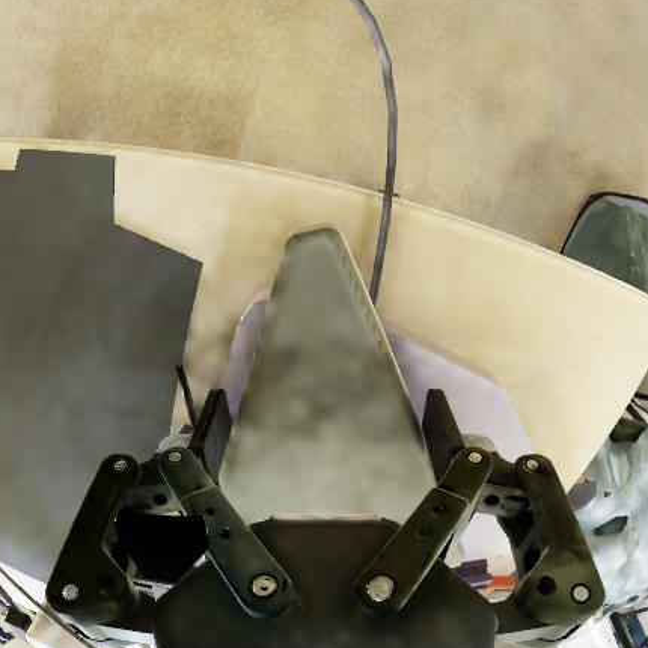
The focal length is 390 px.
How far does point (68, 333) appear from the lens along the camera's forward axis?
0.174 meters

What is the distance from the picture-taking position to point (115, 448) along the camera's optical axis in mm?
207

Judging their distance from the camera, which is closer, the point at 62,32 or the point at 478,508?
the point at 478,508

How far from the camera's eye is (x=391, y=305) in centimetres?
16.9

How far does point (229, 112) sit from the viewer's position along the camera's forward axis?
776mm

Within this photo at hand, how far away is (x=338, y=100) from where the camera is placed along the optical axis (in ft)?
2.518

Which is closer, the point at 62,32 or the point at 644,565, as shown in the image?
the point at 644,565

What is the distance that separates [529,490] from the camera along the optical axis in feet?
0.327

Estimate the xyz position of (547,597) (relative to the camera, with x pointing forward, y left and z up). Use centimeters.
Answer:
(6.6, -5.3, -6.5)

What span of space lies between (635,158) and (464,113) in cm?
54.2

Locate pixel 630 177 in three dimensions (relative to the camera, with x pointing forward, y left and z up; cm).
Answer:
(80.1, -85.3, 41.3)

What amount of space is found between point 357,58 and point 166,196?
79.8cm

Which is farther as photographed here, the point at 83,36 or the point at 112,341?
the point at 83,36

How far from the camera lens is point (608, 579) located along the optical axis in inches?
21.85

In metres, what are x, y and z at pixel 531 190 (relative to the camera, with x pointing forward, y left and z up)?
(0.840, -0.513, 0.332)

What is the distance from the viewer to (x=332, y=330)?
13.1cm

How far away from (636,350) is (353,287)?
0.187 metres

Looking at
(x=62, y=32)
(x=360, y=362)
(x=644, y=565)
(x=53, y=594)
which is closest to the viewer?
(x=53, y=594)

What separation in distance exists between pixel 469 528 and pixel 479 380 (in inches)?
4.77

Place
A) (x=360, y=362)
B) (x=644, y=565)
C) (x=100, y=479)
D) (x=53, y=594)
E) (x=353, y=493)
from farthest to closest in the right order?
(x=644, y=565) → (x=353, y=493) → (x=360, y=362) → (x=100, y=479) → (x=53, y=594)

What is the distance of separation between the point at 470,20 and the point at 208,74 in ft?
2.030

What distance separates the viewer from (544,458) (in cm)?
10.9

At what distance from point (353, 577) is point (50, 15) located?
1264 millimetres
